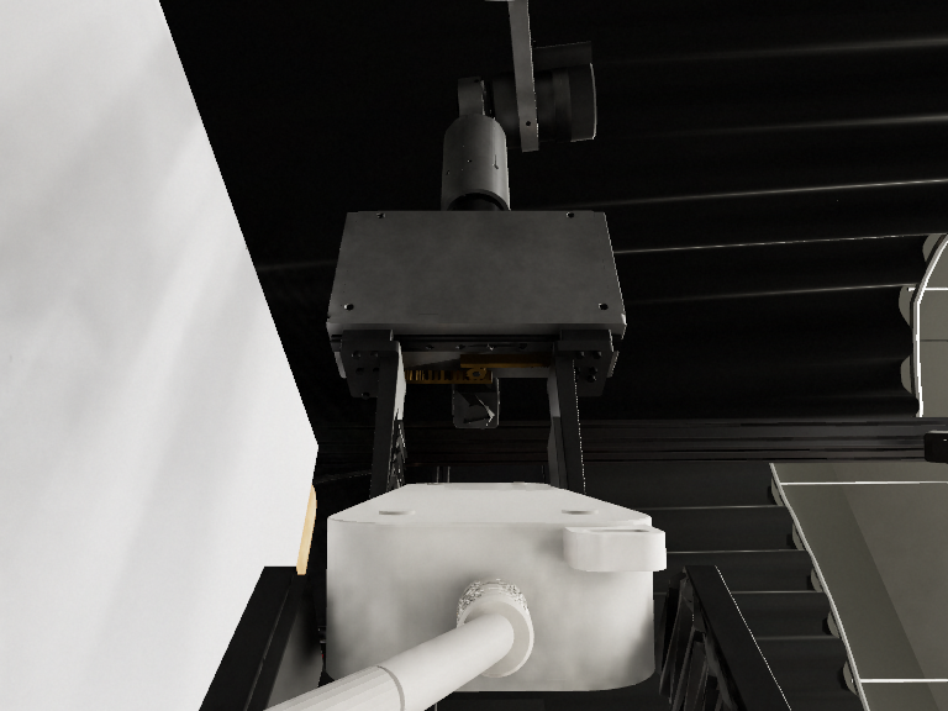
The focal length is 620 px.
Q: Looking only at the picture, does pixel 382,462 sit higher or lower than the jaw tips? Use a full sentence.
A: Pixel 382,462 is higher in the picture.
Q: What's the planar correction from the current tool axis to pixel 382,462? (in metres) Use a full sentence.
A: Aligning the claw with pixel 382,462 in gripper coordinates takes 0.041 metres to the left and 0.041 metres down.
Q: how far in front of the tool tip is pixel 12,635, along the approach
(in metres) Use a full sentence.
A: The fingertips would come level with pixel 12,635 after a forward move of 0.053 metres.
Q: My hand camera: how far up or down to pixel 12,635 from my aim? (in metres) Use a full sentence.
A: In the end effector frame, the vertical misalignment between the approach axis and pixel 12,635 is 0.066 metres down.
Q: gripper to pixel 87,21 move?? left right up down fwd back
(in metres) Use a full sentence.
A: Expressed in the hand's own frame, the displacement to pixel 87,21 is 0.160 metres to the left, 0.122 metres up and 0.190 metres forward.
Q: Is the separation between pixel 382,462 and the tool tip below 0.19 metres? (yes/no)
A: yes
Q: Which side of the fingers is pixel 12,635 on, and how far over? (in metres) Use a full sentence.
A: Centering the tool tip on pixel 12,635 calls for a sideways translation of 0.158 metres to the left.
